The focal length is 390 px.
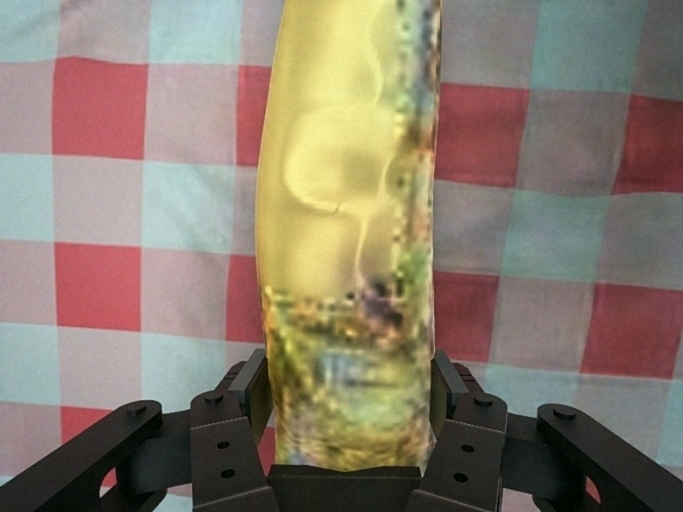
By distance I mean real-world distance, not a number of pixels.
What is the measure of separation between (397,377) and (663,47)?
0.558 feet

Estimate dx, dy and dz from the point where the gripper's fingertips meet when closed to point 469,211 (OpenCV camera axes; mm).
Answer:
(52, -65, 22)

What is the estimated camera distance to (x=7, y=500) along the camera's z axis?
7.0cm

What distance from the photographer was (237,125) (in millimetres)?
170

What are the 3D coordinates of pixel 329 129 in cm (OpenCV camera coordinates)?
(-0.4, -4.0, 12.4)

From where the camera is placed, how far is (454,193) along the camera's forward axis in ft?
0.56

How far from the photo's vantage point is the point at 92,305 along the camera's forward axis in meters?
0.18

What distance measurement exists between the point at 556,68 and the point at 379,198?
0.337ft

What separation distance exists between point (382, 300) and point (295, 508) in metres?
0.07

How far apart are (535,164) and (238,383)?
0.15 metres

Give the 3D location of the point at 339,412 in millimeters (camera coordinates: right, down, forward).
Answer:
(-1, 52, 130)

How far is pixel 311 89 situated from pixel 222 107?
0.06 m

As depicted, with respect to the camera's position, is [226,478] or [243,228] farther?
[243,228]

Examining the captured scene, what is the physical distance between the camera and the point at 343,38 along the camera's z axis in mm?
118

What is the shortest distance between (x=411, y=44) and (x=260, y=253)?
82 millimetres

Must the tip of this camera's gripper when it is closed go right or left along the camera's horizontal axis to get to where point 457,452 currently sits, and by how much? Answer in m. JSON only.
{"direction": "right", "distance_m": 0.019}

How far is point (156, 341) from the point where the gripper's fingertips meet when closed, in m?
0.10

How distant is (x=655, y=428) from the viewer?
179 millimetres

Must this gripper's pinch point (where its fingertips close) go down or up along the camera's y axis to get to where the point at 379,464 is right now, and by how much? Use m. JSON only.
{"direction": "down", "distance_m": 0.028}

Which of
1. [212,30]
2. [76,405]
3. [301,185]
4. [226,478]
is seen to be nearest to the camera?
[226,478]

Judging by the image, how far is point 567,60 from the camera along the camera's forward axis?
0.529 ft

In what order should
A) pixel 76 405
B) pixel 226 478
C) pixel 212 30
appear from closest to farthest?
1. pixel 226 478
2. pixel 212 30
3. pixel 76 405

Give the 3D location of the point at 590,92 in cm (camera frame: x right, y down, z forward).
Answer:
(10.3, -6.8, 16.3)

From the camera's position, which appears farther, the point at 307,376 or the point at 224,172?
the point at 224,172

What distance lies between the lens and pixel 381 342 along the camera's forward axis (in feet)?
0.43

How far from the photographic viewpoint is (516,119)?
165 millimetres

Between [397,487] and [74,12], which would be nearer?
[397,487]
